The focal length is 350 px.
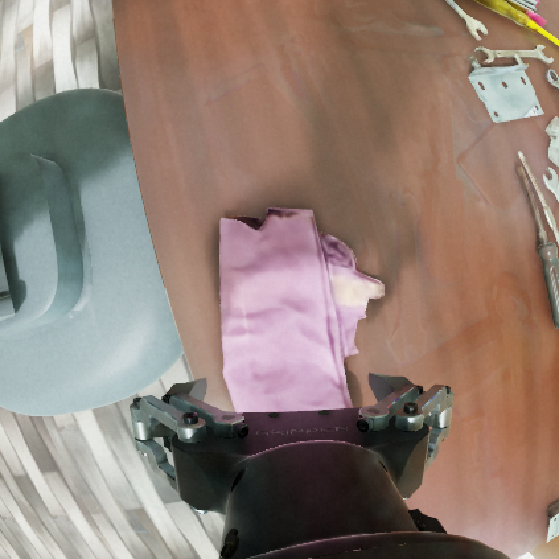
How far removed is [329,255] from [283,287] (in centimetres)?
4.2

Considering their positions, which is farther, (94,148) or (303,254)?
(94,148)

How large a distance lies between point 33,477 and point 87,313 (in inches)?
28.73

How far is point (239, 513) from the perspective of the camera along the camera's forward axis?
0.213 feet

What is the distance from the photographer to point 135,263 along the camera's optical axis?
44.7 cm

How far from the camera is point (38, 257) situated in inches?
14.37

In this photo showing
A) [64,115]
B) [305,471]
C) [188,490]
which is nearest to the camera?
[305,471]

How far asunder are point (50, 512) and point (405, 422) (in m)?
1.14

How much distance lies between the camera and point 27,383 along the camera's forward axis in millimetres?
443

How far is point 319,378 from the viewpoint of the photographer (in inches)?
9.52

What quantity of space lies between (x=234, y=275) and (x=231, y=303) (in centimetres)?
2.0

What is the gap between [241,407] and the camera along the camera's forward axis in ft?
0.80

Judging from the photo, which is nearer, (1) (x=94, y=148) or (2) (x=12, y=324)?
(2) (x=12, y=324)

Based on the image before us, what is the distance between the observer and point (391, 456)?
0.10 metres

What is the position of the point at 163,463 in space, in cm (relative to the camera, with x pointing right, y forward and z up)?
(-5.0, 13.0, -7.8)

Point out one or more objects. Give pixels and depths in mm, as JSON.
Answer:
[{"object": "grey metal bracket", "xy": [496, 95], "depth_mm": 257}, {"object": "purple cloth", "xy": [267, 296], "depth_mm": 247}, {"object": "open end wrench", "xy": [489, 53], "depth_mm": 253}]

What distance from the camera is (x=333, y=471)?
0.227 ft

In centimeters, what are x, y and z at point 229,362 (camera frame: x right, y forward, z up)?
(-3.6, 24.4, -6.0)
